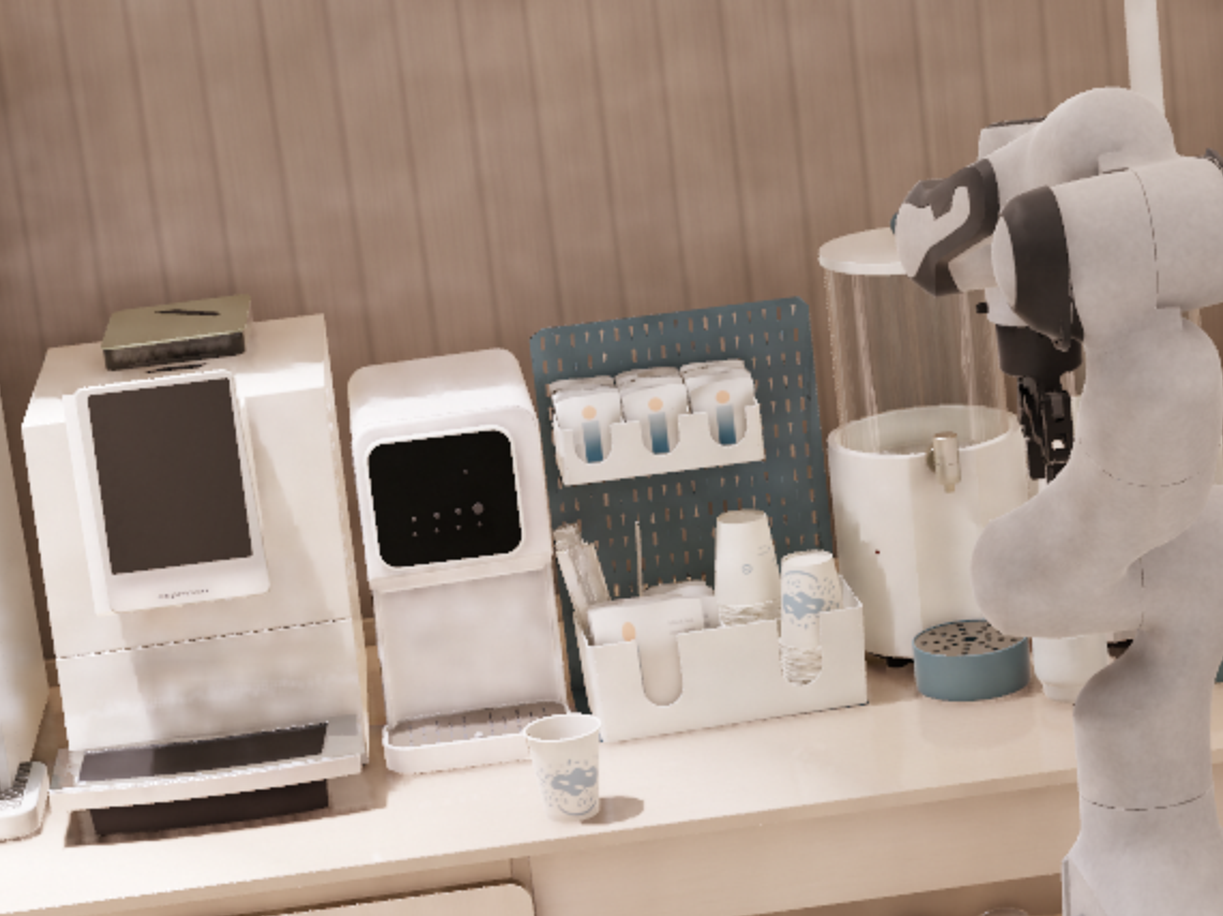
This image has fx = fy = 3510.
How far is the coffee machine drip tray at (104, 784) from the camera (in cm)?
337.5
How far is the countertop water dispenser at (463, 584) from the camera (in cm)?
373.8
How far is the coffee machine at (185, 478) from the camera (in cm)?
366.2
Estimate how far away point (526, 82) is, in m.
3.809
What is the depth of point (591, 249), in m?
3.863
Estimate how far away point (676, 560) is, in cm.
368.7
